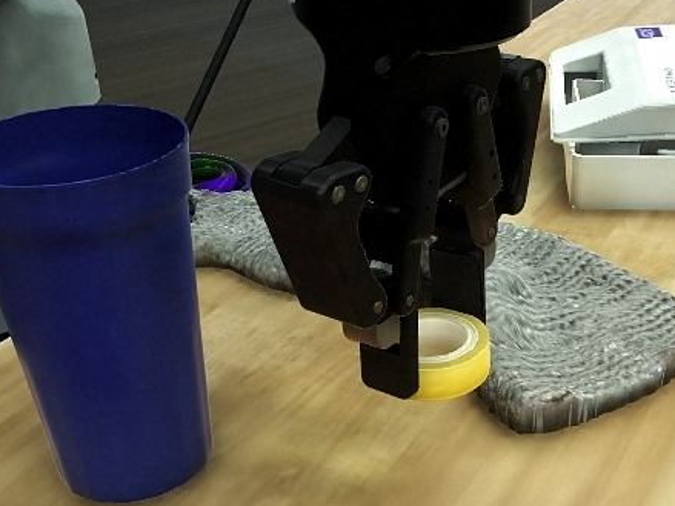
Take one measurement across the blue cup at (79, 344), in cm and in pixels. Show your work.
Actual span: about 16.3 cm
Opposite edges: (61, 108), (92, 501)
Span in the image = sqrt((92 - 61)^2 + (501 - 108)^2) = 394 px
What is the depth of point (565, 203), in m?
0.66
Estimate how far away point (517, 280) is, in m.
0.51
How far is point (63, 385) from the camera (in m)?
0.36
